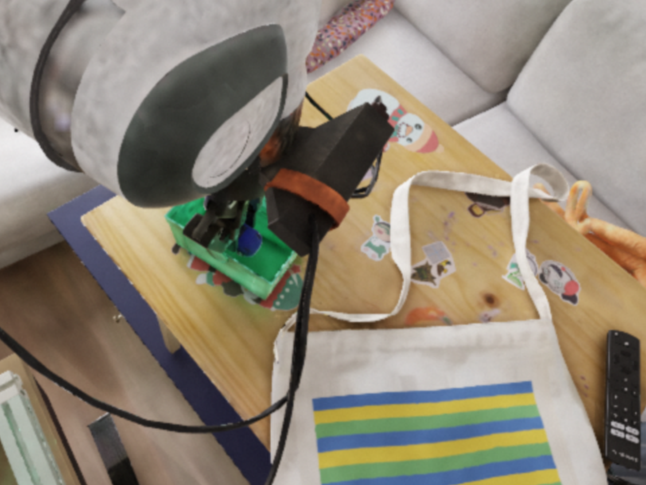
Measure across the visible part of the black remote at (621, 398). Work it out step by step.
True size ≈ 15.5 cm
Edge pixels: (621, 331), (621, 465)
Size in the image = 465 − 331 = 134 px
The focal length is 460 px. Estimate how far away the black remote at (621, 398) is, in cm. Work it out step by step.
Depth = focal length × true size ÷ size in the image = 460 × 15.5 ÷ 134 = 53.2 cm
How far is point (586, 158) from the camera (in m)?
1.33
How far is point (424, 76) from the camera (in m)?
1.52
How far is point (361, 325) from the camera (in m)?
0.54
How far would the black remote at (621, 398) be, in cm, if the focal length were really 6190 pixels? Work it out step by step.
Depth = focal length × true size ÷ size in the image = 6190 × 15.5 ÷ 134 = 716.0 cm
